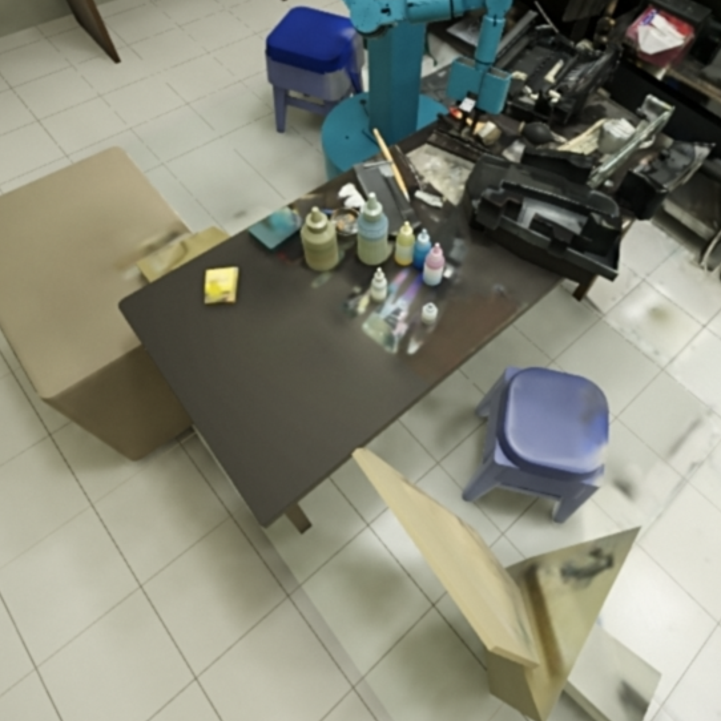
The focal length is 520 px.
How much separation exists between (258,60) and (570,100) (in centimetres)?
192.3

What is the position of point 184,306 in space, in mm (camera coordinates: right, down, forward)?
(-371, -120, 1143)

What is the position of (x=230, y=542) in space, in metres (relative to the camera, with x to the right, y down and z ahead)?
(-0.375, 0.531, 1.630)

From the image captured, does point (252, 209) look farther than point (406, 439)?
Yes

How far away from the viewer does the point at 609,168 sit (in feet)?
4.11

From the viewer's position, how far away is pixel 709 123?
180.0cm

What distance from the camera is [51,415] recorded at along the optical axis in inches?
71.59

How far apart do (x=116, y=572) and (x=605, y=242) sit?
1581 mm

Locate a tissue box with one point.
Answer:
(644, 36)

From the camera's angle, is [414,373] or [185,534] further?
[185,534]

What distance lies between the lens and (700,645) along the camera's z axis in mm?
1461

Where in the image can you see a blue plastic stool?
(314, 47)

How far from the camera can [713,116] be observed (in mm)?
1808

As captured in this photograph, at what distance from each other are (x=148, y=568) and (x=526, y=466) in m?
1.11

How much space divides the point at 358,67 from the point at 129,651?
2.22 meters

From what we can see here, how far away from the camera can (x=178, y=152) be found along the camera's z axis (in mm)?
2345

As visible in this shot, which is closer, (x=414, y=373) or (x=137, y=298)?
(x=414, y=373)

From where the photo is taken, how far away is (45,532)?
1660 mm

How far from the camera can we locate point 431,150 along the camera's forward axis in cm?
133.5
